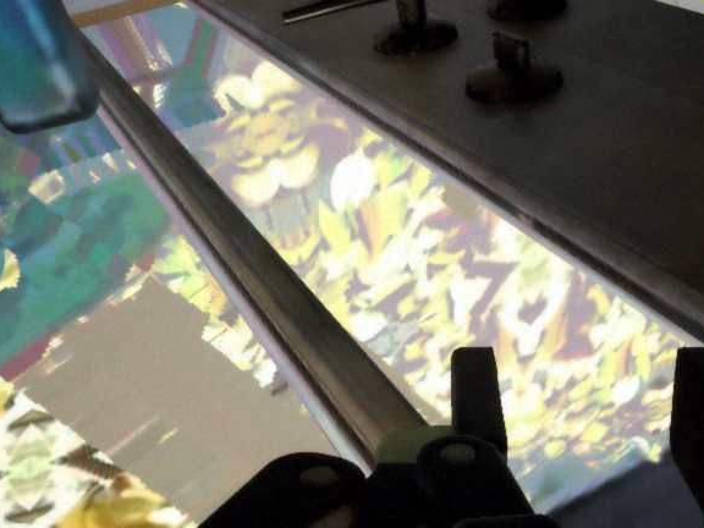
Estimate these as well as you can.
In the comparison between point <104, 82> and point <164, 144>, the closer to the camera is point <164, 144>.
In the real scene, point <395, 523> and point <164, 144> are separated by 0.544 metres, point to point.
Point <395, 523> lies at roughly 0.118 metres from the camera.
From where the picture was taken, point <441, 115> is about 0.600 metres away.
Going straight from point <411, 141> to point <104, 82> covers 0.309 metres.
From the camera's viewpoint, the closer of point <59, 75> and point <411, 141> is point <59, 75>.
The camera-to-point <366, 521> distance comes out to 0.118 metres.
